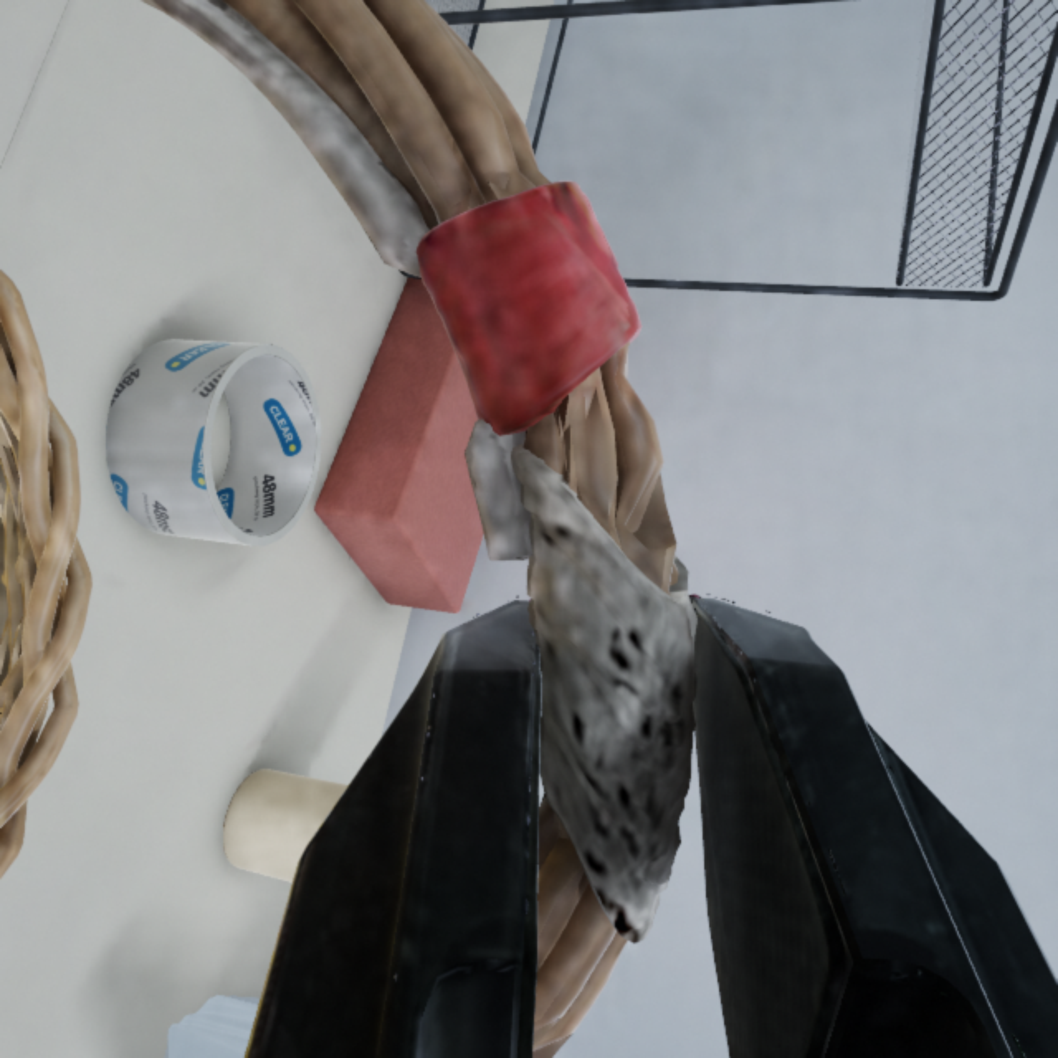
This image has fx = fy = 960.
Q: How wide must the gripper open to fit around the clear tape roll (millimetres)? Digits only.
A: 96
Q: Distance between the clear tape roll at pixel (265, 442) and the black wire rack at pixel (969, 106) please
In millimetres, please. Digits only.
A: 336
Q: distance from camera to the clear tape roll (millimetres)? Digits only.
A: 456
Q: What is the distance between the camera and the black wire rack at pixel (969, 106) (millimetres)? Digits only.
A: 389
